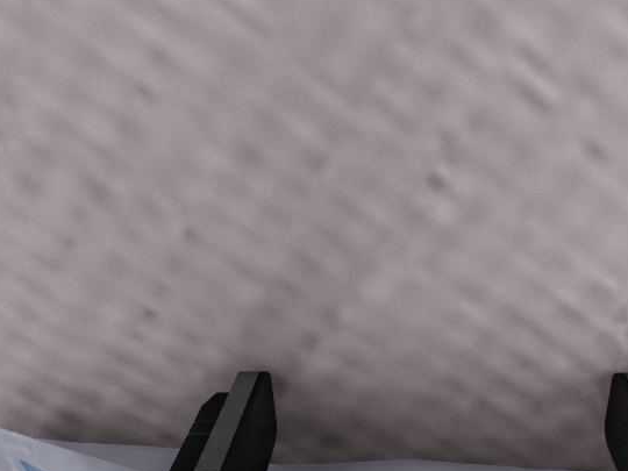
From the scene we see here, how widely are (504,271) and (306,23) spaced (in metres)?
0.066

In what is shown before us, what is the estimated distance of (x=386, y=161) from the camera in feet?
0.439

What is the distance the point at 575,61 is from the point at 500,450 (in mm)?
99

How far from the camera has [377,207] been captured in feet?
0.453

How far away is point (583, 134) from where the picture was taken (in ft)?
0.407

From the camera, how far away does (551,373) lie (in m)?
0.147

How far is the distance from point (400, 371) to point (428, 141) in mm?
58

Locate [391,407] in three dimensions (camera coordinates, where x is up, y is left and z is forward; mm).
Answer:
(-44, -20, 158)

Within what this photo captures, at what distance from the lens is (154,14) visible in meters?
0.131

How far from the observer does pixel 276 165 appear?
13.8 centimetres

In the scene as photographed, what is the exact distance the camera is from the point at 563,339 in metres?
0.142

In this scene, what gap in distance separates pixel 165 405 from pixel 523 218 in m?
0.103

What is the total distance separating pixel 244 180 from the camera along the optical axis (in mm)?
141

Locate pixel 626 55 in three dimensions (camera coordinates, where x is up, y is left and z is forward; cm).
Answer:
(3.5, -6.0, 11.7)

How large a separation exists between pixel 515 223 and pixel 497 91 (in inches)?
1.14

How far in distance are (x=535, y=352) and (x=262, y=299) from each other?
0.219 ft

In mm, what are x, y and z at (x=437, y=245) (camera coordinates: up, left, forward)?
(-2, -28, 139)

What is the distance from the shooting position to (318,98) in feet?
0.431
